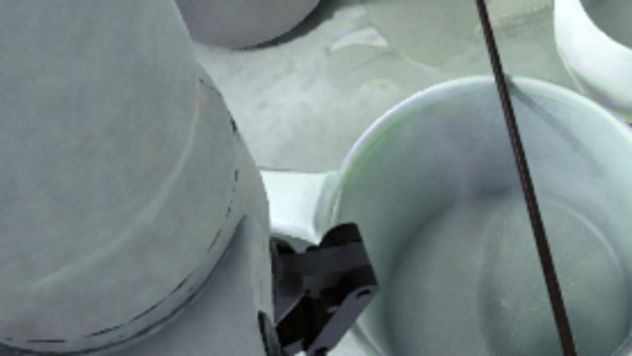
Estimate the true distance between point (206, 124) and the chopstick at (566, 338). 27.4 centimetres.
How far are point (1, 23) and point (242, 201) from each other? 12.9 centimetres.
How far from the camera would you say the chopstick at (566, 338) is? 56.7 centimetres.
